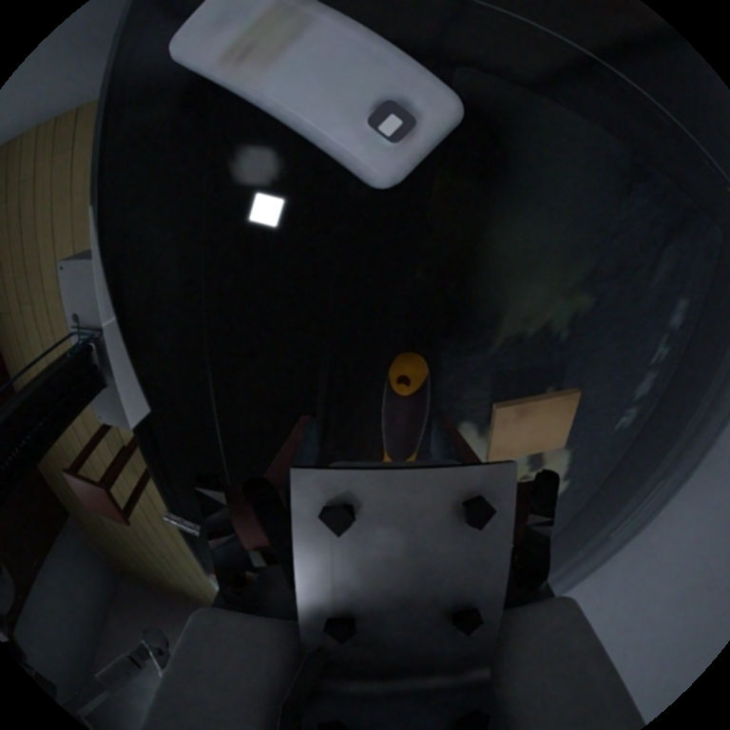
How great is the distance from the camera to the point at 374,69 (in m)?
0.10

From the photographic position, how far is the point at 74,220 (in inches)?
31.62

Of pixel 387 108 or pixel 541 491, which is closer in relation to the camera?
pixel 541 491

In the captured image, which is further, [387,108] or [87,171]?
[87,171]

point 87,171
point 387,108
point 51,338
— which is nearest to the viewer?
point 387,108

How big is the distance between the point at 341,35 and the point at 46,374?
824 mm

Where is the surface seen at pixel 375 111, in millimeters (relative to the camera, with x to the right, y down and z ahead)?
(5, -110, 106)

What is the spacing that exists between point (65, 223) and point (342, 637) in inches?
63.31

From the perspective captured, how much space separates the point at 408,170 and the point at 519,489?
0.14 m

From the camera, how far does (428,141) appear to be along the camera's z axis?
11.4 cm

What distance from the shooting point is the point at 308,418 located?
0.504ft

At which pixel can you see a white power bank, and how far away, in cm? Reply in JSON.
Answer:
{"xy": [343, 102], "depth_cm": 10.4}

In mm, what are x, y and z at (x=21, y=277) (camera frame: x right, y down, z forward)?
(-1773, -454, 874)

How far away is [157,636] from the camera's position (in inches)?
17.54

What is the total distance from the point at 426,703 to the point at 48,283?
1.80 metres

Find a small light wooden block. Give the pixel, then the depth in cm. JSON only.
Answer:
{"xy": [542, 420], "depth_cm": 22.4}

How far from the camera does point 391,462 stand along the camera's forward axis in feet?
0.16

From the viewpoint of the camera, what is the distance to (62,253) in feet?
2.82

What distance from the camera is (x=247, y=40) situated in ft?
0.27
